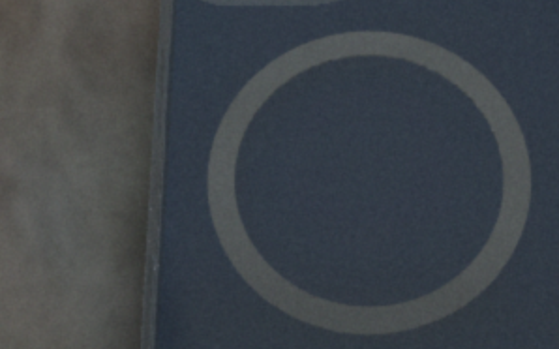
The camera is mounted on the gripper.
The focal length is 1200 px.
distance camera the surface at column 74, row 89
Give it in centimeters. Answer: 22.5
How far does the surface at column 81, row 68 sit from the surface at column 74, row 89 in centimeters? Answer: 0.4
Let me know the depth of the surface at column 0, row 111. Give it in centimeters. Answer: 22.4
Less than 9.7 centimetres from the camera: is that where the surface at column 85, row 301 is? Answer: no
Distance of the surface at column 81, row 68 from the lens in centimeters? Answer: 22.6
